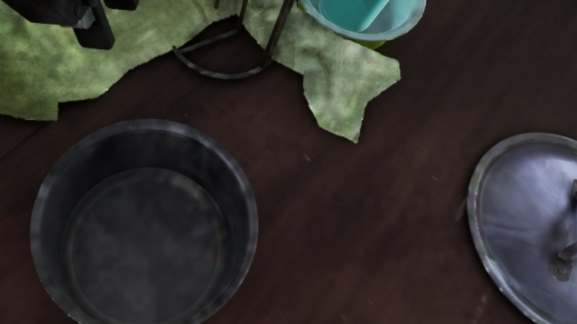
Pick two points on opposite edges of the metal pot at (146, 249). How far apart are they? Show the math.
True size ≈ 14.2 cm
Opposite edges: (33, 210), (221, 307)
Apparent size = √((221 − 33)² + (307 − 210)²) = 212 px
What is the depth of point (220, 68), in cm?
59.1
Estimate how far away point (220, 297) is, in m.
0.40
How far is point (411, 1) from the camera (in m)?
0.61
